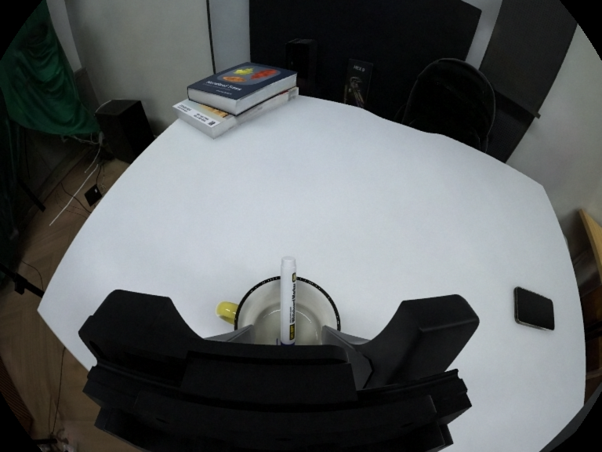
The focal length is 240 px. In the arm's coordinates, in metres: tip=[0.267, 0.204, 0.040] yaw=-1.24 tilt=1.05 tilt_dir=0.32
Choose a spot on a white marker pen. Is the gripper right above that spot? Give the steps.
White marker pen: pixel (286, 318)
Going straight down, the gripper lands at: (287, 342)
Gap right in the picture ≈ -0.001 m
Gap up in the picture ≈ 0.022 m
Picture right, in the arm's axes = (cos(yaw), sin(yaw)) = (cos(-1.24), sin(-1.24)) = (0.325, -0.946)
Picture up, in the arm's axes = (-sin(yaw), cos(yaw)) = (0.946, 0.325)
Move = gap right × picture right + gap up × picture up = -0.001 × (0.325, -0.946) + 0.022 × (0.946, 0.325) = (0.020, 0.008) m
Target = tip + move = (0.267, 0.204) + (0.020, 0.008) = (0.287, 0.212) m
Length of the move = √(0.020² + 0.008²) = 0.022 m
Lined up (within 0.02 m)? 0.022 ≥ 0.02, so no
